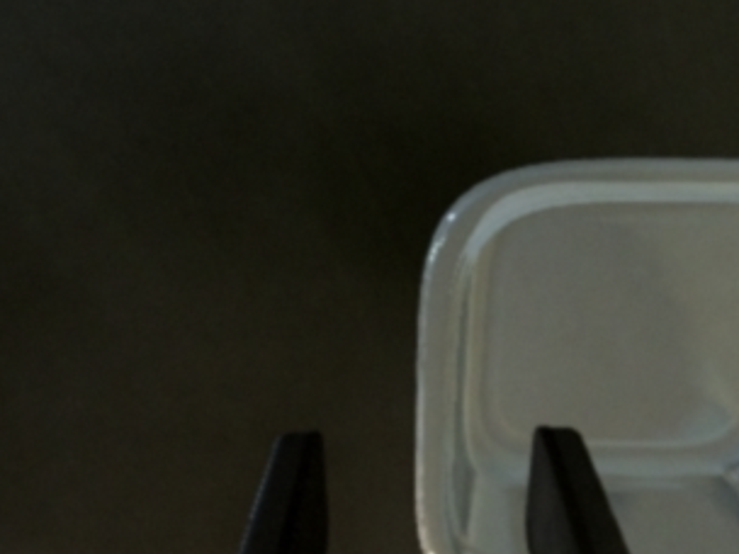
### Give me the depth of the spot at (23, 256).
13.8 cm

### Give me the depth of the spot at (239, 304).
13.8 cm

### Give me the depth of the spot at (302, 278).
13.5 cm

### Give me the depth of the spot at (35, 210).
13.4 cm

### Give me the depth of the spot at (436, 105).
12.0 cm

